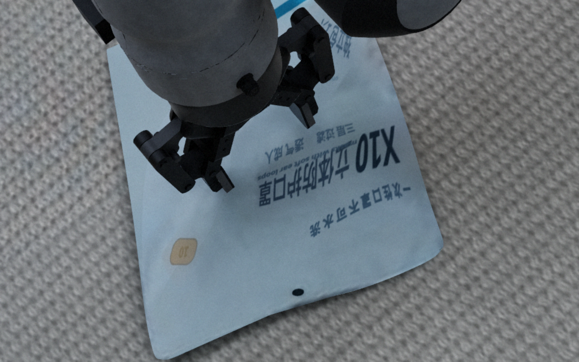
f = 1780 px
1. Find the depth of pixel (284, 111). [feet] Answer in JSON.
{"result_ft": 4.0}
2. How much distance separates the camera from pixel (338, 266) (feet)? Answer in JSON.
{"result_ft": 3.9}
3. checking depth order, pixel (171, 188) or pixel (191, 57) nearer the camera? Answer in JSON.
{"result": "pixel (191, 57)"}
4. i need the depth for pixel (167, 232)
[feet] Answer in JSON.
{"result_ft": 3.9}
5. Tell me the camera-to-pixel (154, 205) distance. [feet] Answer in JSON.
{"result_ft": 4.0}
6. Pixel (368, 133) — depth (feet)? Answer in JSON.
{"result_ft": 4.0}
